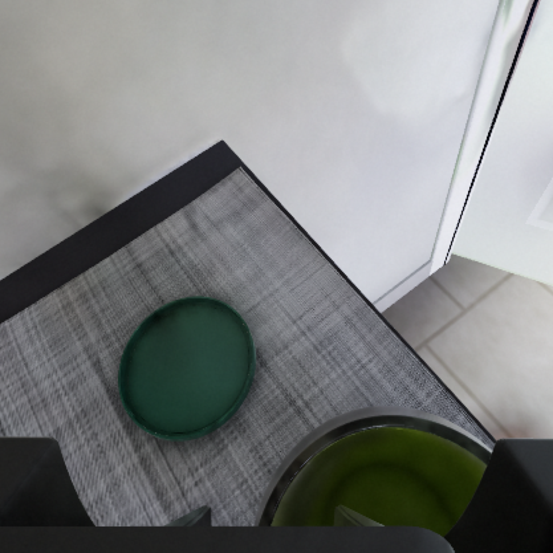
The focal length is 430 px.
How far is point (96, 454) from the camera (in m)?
0.256
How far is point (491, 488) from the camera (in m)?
0.050
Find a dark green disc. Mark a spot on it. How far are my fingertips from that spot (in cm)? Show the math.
Where the fingertips would meet: at (273, 517), depth ≈ 14.2 cm
Dark green disc: at (169, 368), depth ≈ 27.1 cm
Ahead = object depth − fingertip depth = 27.1 − 14.2 = 12.9 cm
Right of the fingertips ≈ -6.9 cm
Down from the fingertips ≈ -1.4 cm
Straight-line distance = √(ahead² + right² + down²) = √(12.9² + (-6.9)² + (-1.4)²) = 14.7 cm
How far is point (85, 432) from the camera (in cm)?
26.3
